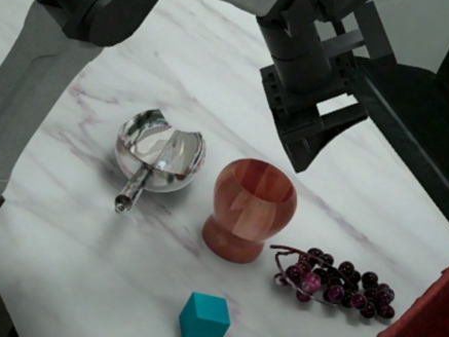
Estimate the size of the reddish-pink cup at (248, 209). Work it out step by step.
Real size ~ 12.2 cm
Opposite edges: (224, 259), (271, 164)
Size in pixels = sqrt((271 - 224)**2 + (259 - 164)**2) = 106 px
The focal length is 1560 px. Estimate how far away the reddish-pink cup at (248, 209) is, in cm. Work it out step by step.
Depth = focal length * real size / size in pixels = 1560 * 12.2 / 106 = 179.5 cm
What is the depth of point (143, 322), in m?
1.658
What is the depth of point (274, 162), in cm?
199.4
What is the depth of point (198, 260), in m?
1.777
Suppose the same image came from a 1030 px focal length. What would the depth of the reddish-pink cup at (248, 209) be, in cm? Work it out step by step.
Depth = focal length * real size / size in pixels = 1030 * 12.2 / 106 = 118.5 cm
